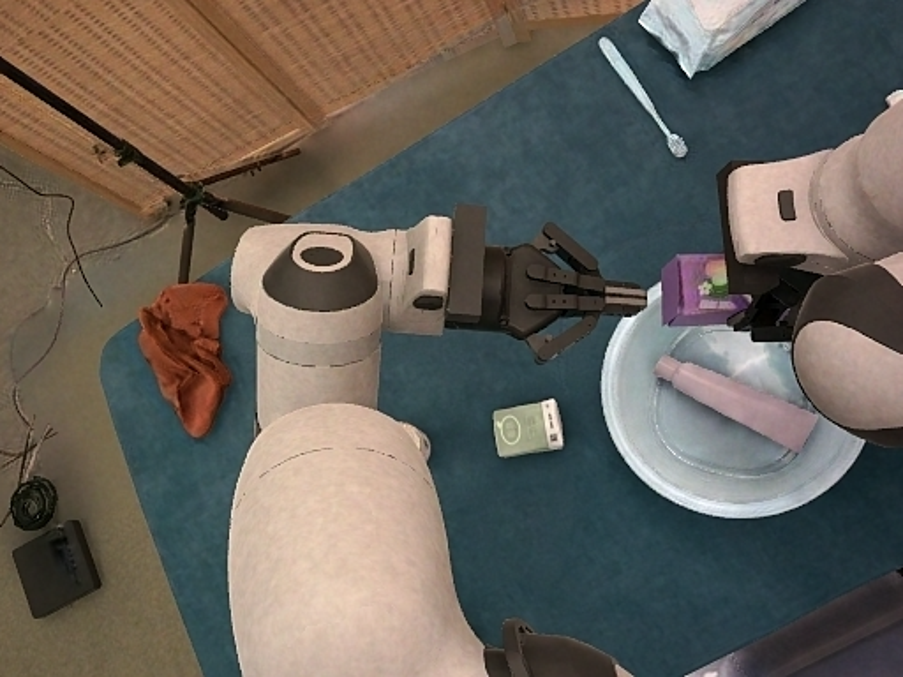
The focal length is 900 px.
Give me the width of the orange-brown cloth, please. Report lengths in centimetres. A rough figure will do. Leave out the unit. 10
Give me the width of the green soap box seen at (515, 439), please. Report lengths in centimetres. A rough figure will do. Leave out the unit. 7
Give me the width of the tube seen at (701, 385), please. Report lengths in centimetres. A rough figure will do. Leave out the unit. 4
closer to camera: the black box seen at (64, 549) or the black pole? black pole
